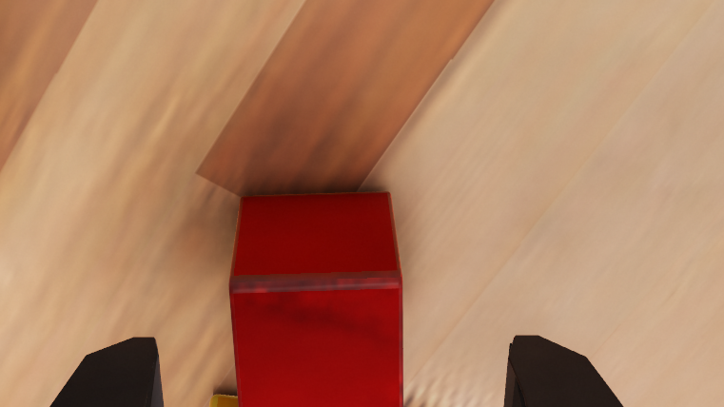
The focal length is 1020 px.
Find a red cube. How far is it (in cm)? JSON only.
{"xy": [295, 257], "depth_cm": 17.0}
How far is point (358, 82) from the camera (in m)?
0.183
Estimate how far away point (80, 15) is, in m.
0.178
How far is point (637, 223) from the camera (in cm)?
19.5
